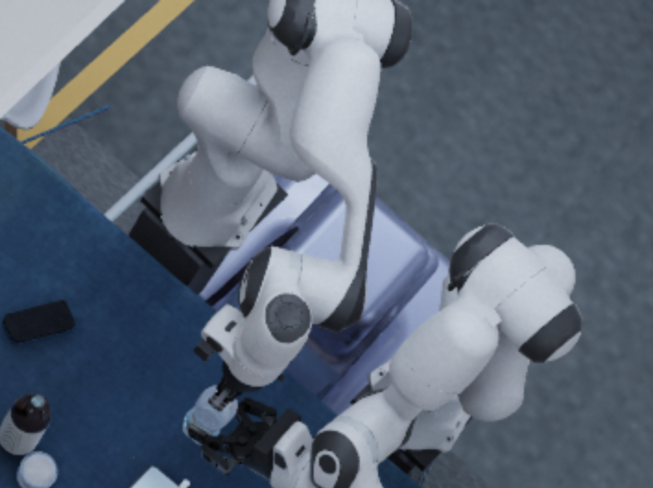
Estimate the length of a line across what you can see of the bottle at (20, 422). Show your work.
Real size: about 6.7 cm
Edges: (5, 414), (42, 435)
Apparent size = sqrt((42 - 5)^2 + (435 - 414)^2) = 43 px
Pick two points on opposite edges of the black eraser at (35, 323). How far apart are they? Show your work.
Real size: about 11.8 cm
Edges: (3, 332), (71, 314)
Apparent size = sqrt((71 - 3)^2 + (332 - 314)^2) = 70 px
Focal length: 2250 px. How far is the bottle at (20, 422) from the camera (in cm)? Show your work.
Depth = focal length * real size / apparent size = 2250 * 6.7 / 43 = 350.6 cm
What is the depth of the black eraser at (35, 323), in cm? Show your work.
Depth = focal length * real size / apparent size = 2250 * 11.8 / 70 = 379.3 cm
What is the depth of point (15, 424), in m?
3.521
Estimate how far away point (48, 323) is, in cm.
371.3
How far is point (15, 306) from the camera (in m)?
3.734
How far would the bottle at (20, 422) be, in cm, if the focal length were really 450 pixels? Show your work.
Depth = focal length * real size / apparent size = 450 * 6.7 / 43 = 70.1 cm
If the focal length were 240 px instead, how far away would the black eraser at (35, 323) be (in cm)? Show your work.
Depth = focal length * real size / apparent size = 240 * 11.8 / 70 = 40.5 cm
